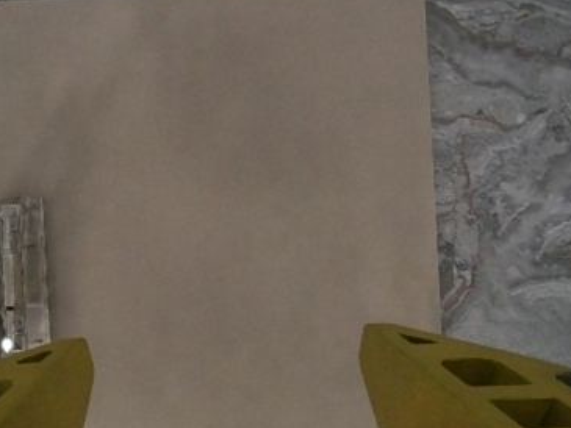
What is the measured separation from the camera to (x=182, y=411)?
193 millimetres

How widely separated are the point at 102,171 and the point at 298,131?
104mm

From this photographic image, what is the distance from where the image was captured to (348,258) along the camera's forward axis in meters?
0.212

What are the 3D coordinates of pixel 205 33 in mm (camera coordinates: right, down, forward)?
(-46, -93, 206)

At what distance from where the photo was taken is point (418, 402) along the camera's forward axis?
0.075 meters

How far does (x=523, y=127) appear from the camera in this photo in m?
0.233

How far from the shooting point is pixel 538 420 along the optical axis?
0.068 m

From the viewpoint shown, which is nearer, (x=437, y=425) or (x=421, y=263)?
(x=437, y=425)

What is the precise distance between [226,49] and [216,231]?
9.5 centimetres

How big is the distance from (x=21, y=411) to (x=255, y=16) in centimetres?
20.7

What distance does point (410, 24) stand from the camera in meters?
0.225

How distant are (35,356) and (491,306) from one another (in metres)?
0.218

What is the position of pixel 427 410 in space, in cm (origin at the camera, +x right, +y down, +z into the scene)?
(2.3, 3.4, 7.2)

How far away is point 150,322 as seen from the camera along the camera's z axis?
0.193 metres

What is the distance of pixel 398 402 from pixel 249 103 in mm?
163

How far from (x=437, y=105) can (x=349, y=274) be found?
0.099 metres

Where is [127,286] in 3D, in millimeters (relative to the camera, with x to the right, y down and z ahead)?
(-85, 38, 192)

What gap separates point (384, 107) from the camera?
0.721 feet

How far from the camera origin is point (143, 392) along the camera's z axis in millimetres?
190

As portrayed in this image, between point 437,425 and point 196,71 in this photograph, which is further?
point 196,71
